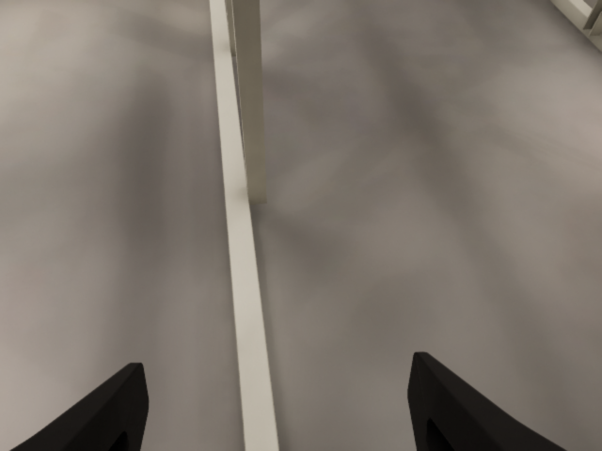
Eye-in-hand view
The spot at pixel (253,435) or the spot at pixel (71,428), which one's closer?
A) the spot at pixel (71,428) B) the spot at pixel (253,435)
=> A)
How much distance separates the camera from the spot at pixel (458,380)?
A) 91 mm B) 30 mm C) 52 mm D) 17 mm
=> A)
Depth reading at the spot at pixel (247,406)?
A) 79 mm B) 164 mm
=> B)
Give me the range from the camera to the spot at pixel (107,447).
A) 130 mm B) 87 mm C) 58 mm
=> B)
